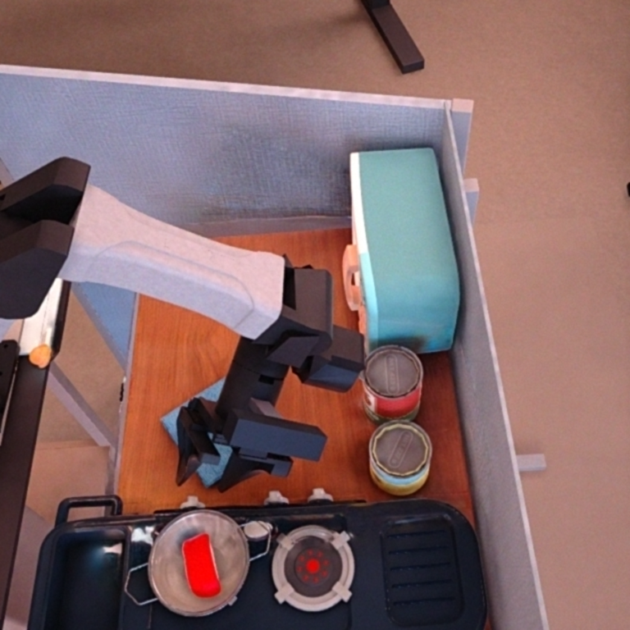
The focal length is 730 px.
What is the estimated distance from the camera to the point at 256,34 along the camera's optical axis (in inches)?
93.09

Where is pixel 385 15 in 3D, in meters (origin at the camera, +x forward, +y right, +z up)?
(2.309, 0.226, 0.951)

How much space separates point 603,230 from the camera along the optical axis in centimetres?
184.6

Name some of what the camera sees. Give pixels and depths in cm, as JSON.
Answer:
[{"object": "silver metal wok", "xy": [168, 591], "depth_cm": 70.6}, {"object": "tomato sauce can", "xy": [381, 414], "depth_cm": 81.0}]

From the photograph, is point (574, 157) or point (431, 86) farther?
point (431, 86)

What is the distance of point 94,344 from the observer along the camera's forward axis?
5.850ft

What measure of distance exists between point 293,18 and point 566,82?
901mm

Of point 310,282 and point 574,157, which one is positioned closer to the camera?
point 310,282

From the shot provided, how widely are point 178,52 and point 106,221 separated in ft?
6.457

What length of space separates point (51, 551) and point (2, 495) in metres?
0.135

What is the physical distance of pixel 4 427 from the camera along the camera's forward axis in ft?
2.906

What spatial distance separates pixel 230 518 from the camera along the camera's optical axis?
0.720 metres

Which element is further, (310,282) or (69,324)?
(69,324)

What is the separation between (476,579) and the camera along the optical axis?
27.64 inches

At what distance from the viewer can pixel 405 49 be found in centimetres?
221.7

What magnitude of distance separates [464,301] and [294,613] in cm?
36.4

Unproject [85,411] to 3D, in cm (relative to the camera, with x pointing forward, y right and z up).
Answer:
(131.9, -41.6, -17.5)

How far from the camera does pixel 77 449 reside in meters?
1.445
